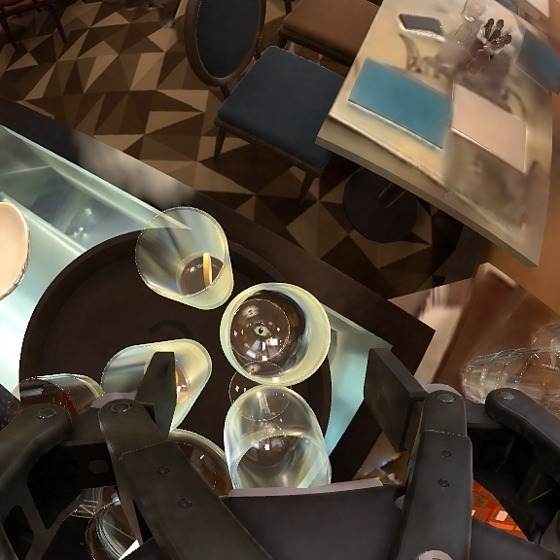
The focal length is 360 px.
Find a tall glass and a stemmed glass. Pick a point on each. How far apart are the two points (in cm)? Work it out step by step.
Tall glass: at (182, 243), depth ≈ 30.7 cm
Stemmed glass: at (275, 322), depth ≈ 27.0 cm
Offset across the image ≈ 9.9 cm
Depth offset = 30.7 - 27.0 = 3.7 cm
Straight-line distance = √(offset across the image² + depth offset²) = √(9.9² + 3.7²) = 10.6 cm
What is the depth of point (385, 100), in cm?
87.6
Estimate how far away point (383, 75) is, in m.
0.89
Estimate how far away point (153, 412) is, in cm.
8.9
